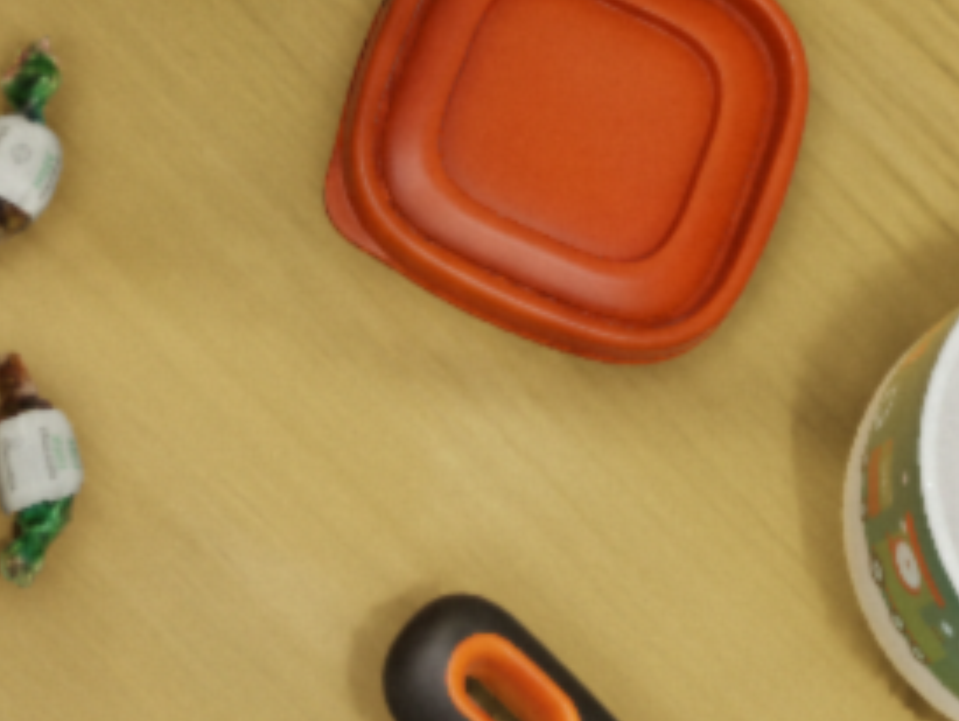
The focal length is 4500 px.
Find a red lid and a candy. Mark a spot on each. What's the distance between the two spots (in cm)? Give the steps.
Red lid: at (621, 54), depth ≈ 114.6 cm
Candy: at (15, 148), depth ≈ 108.3 cm
Offset in the image plane ≈ 14.7 cm
Depth offset = 114.6 - 108.3 = 6.3 cm
Total distance = sqrt(offset in the image plane^2 + depth offset^2) = sqrt(14.7^2 + 6.3^2) = 16.0 cm
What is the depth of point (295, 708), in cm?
107.4
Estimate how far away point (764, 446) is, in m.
1.130
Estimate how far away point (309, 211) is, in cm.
111.5
